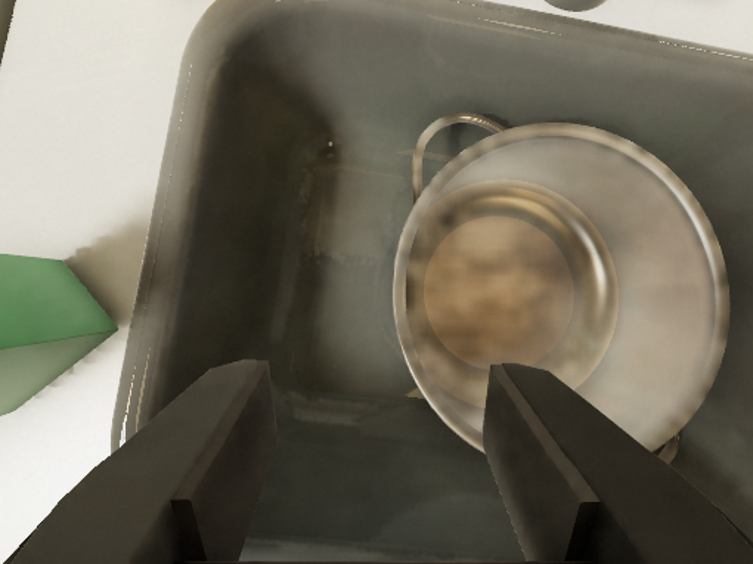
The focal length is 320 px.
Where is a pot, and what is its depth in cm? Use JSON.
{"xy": [558, 262], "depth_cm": 16.7}
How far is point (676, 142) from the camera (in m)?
0.139
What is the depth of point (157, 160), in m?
0.098
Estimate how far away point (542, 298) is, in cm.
16.5
